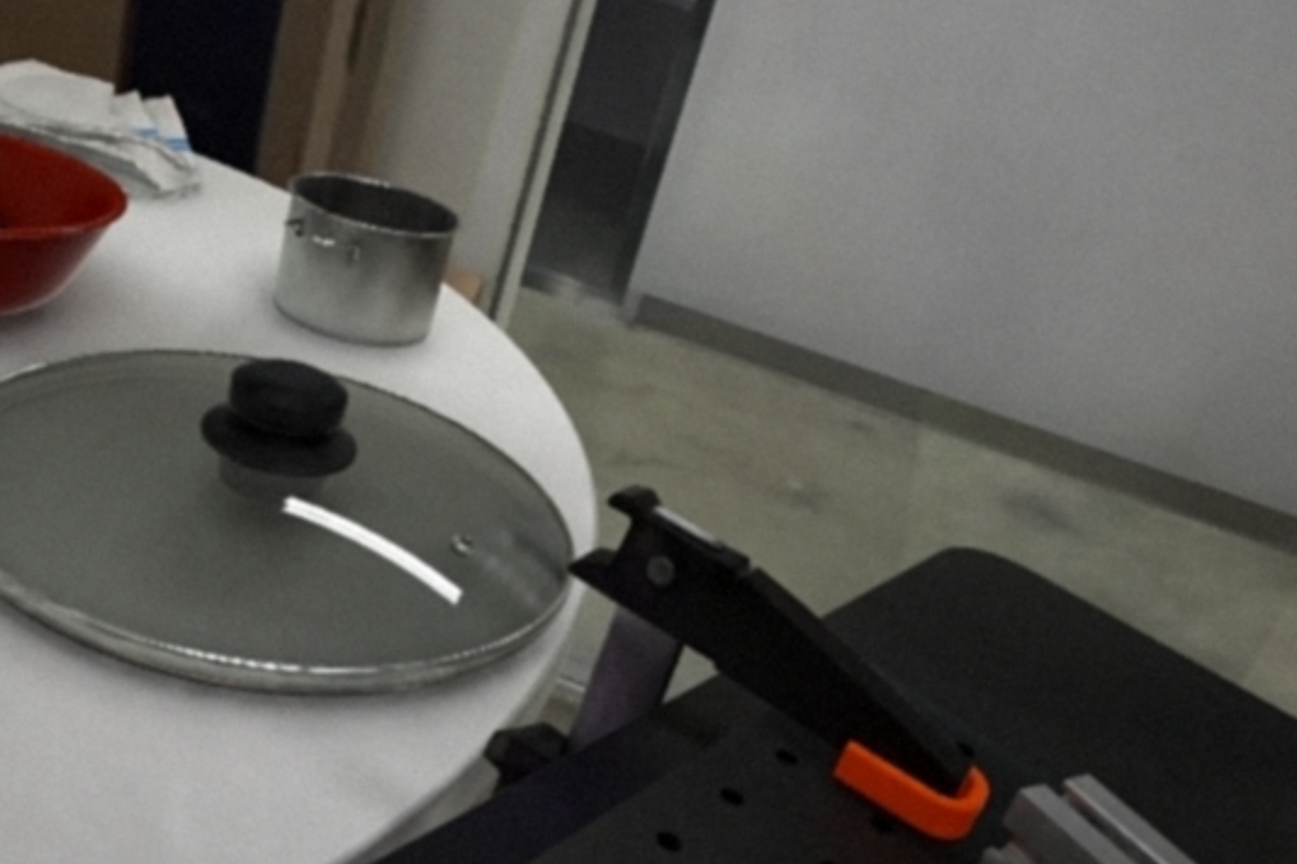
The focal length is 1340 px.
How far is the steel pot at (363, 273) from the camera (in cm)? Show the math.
Real size ~ 8.7 cm
Opposite edges: (282, 242), (442, 282)
Apparent size = sqrt((442 - 282)**2 + (282 - 242)**2) = 165 px
Distance = focal length * real size / apparent size = 1340 * 8.7 / 165 = 70.7 cm
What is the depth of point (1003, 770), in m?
0.331
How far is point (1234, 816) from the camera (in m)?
0.372
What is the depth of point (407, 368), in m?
0.703
